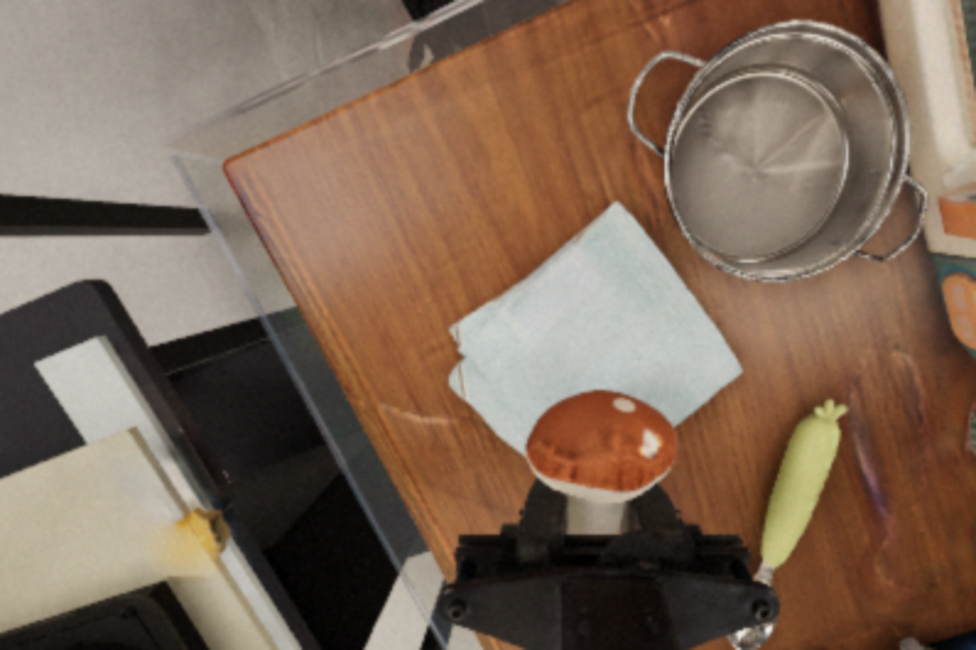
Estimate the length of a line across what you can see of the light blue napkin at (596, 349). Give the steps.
True size ≈ 12.4 cm
Edge pixels: (492, 429), (684, 284)
Size in the image = sqrt((684 - 492)^2 + (429 - 284)^2) = 241 px
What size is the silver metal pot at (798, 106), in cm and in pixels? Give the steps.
True size ≈ 10.2 cm
Edge pixels: (662, 182), (909, 123)
Size in the image = sqrt((909 - 662)^2 + (182 - 123)^2) = 254 px
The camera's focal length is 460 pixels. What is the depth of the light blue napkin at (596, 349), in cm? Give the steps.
Distance from the camera = focal length * true size / size in the image = 460 * 12.4 / 241 = 23.7 cm
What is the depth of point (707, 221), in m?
0.224
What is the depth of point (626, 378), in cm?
23.5
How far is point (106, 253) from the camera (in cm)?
89.8
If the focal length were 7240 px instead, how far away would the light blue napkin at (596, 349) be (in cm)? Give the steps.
Distance from the camera = focal length * true size / size in the image = 7240 * 12.4 / 241 = 372.5 cm
